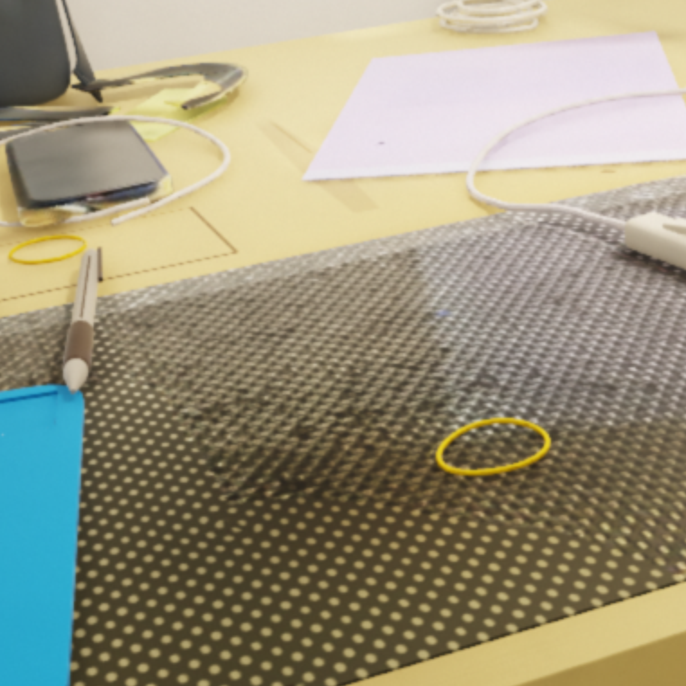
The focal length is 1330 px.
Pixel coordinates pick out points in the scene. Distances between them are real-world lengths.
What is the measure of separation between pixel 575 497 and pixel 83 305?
25.2cm

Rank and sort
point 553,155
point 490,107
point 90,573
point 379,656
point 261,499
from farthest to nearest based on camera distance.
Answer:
point 490,107, point 553,155, point 261,499, point 90,573, point 379,656

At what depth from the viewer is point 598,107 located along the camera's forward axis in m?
0.816

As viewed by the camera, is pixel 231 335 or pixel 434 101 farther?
pixel 434 101

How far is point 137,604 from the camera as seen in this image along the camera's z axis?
370 mm

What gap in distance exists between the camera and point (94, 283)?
1.950 ft

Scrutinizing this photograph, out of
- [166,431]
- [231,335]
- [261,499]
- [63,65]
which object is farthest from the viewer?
[63,65]

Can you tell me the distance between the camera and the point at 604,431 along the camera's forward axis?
17.05 inches

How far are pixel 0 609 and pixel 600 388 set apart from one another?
0.216 m

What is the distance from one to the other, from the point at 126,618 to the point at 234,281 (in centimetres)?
25.9

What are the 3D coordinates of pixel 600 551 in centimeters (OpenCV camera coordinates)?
(7.2, 5.9, 36.8)

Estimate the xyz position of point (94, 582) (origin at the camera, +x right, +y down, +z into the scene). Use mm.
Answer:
(-71, 69, 383)

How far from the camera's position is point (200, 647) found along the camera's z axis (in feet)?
1.140

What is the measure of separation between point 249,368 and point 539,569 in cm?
18.1

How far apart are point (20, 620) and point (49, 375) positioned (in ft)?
0.583

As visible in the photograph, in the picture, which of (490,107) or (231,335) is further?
(490,107)

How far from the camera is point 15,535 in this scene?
1.325ft

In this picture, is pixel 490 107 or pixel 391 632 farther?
pixel 490 107

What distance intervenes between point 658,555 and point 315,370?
17.8cm

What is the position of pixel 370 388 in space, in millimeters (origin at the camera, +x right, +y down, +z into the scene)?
(10, 16, 483)

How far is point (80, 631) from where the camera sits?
1.184 feet

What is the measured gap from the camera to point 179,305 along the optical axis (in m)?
0.581

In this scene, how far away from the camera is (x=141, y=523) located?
0.411 m
